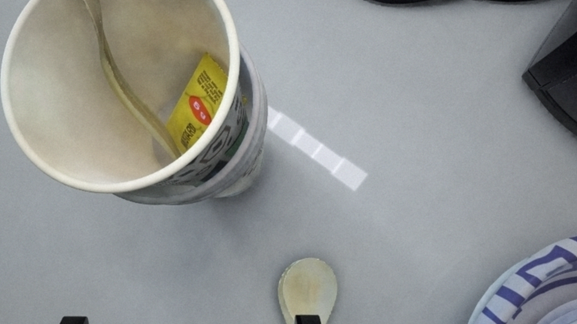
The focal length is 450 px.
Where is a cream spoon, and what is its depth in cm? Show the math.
Pixel: (314, 295)
Endpoints: (283, 283), (336, 298)
Size in the image = √((336 - 283)² + (298 - 283)²) = 55 px
Real size ≈ 3.6 cm
Depth = focal length × real size / size in the image = 450 × 3.6 / 55 = 29.5 cm
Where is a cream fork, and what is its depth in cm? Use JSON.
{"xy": [126, 98], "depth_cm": 19.4}
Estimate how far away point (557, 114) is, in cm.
28.0
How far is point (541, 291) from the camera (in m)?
0.246
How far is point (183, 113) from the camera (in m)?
0.240
